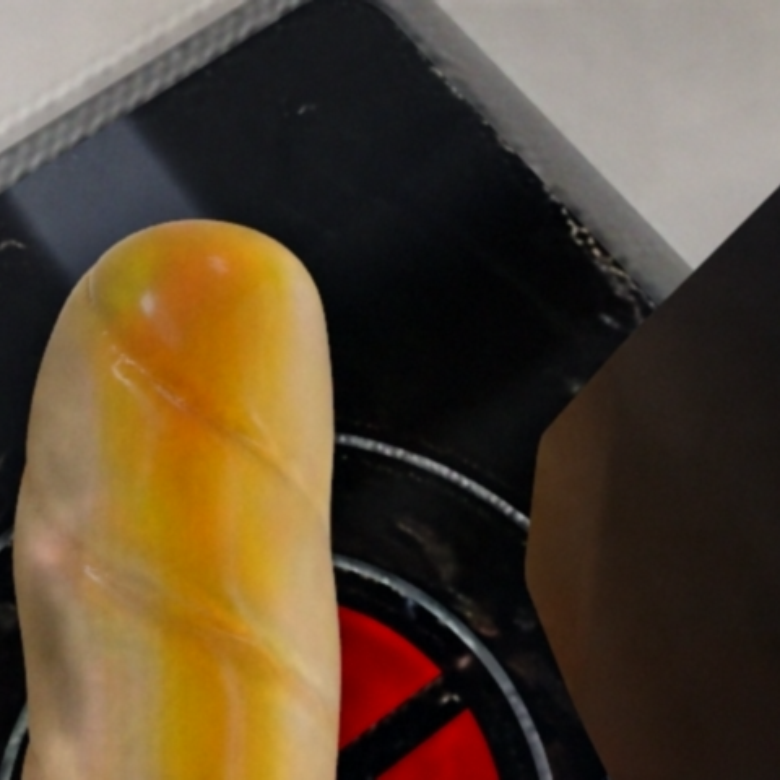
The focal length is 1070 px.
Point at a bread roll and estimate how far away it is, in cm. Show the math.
Pixel: (163, 538)
Edge pixels: (16, 507), (329, 497)
Size in pixels = √((329 − 16)² + (507 − 497)²) = 313 px
True size ≈ 3.1 cm
Depth = focal length × true size ÷ size in pixels = 1070 × 3.1 ÷ 313 = 10.6 cm
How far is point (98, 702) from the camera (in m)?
0.094
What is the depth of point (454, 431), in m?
0.129
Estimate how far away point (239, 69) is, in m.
0.147
